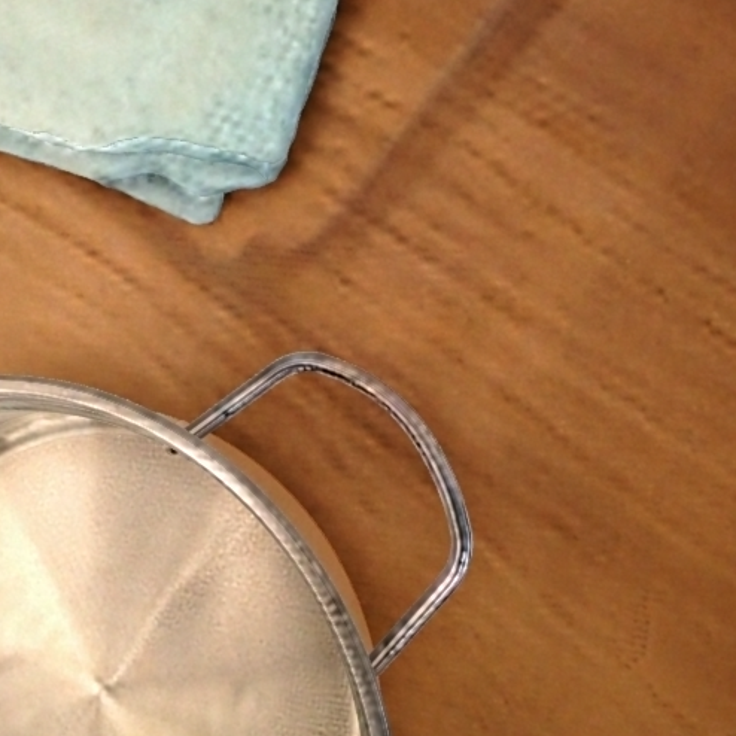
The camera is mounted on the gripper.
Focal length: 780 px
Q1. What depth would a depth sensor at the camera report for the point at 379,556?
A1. 12.1 cm

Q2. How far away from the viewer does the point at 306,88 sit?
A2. 11.7 cm

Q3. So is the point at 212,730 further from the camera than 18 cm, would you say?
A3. no

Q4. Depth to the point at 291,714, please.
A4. 12.1 cm

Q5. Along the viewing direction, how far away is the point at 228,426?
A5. 12.4 cm

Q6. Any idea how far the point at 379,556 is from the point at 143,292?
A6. 5.6 cm

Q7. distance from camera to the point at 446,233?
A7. 11.9 cm

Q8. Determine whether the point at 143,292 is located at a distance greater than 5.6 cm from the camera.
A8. yes

